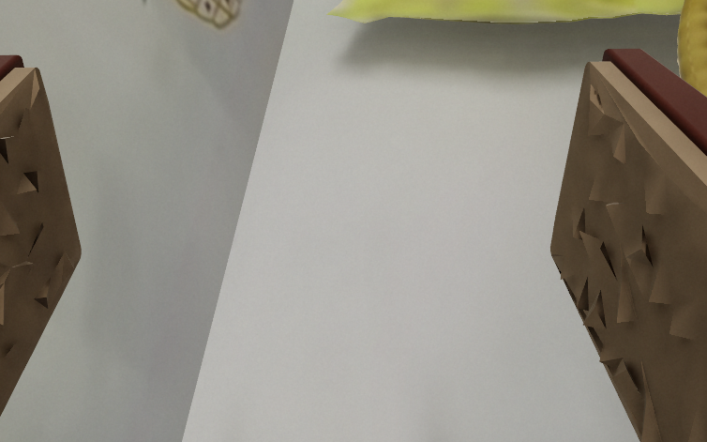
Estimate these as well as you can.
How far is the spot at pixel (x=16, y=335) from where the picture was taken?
6.0 centimetres, roughly.

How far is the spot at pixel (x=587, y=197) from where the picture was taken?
6.8 centimetres, roughly.

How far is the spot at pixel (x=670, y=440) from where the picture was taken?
5.2 centimetres, roughly.

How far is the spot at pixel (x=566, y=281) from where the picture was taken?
7.4 centimetres, roughly.

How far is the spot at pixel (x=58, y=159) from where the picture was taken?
7.0 centimetres, roughly.

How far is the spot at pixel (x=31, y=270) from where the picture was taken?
6.4 centimetres, roughly.

